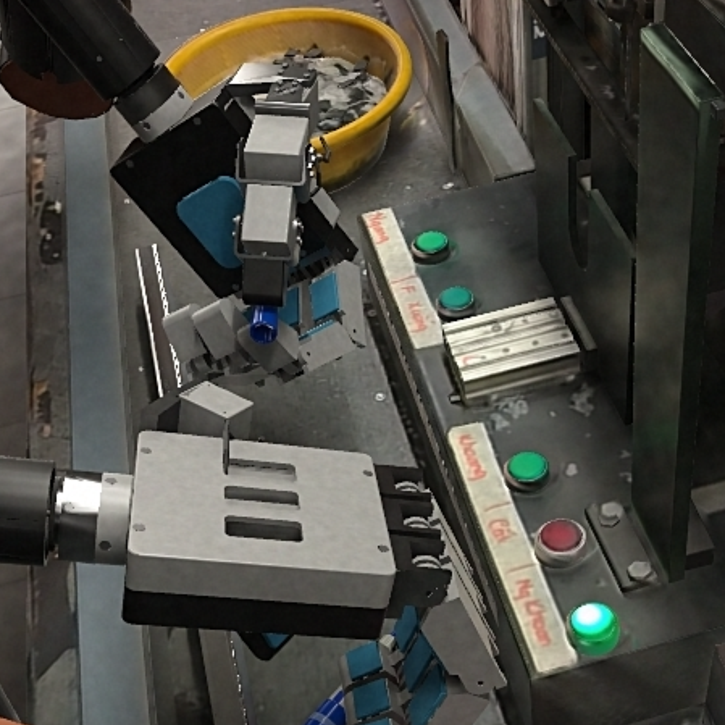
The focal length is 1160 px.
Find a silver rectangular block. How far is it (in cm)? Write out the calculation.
Position in the image: (512, 341)
Edge pixels: (452, 363), (571, 332)
Span in pixels = √((571 - 452)² + (363 - 332)²) = 123 px
Physical span ≈ 8.1 cm
Distance from the camera = focal length × physical span / span in pixels = 1160 × 8.1 / 123 = 76.4 cm
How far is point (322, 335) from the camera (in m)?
0.733
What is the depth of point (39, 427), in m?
0.908
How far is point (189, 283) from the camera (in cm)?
100.3
